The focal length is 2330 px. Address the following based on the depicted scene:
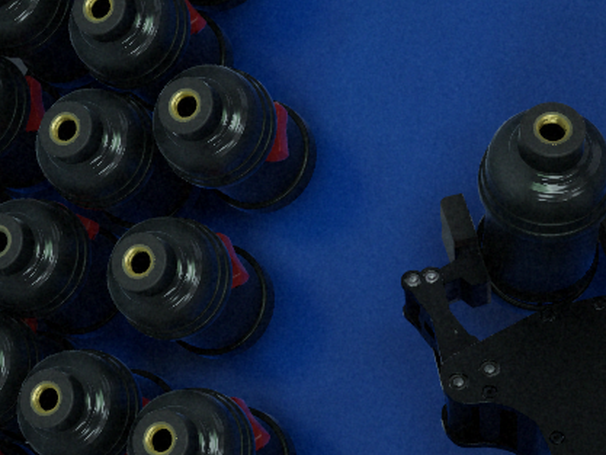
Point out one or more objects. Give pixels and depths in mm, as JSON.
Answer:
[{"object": "black lamp holder", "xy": [61, 262], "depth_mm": 774}]

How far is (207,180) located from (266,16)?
0.088m

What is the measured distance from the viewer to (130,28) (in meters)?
0.776

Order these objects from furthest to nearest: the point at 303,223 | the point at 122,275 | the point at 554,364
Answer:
the point at 303,223 → the point at 122,275 → the point at 554,364

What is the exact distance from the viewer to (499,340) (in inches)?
27.33

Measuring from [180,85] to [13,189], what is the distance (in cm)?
11.7

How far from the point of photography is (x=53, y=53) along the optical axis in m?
0.823

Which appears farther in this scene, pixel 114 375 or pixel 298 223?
pixel 298 223

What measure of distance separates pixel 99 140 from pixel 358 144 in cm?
9.5

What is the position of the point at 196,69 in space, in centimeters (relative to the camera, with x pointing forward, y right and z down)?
(76.9, -3.5, -5.2)

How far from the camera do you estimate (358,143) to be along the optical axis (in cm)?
81.0

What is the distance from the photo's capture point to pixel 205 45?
0.813 metres

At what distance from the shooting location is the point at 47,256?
772mm

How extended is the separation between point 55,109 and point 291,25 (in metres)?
0.103

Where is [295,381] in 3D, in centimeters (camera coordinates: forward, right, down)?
(79.9, -0.2, 5.3)

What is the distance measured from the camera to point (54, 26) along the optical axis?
806 mm

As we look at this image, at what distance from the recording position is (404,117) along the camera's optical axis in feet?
2.645

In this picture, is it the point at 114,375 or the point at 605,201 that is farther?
the point at 114,375
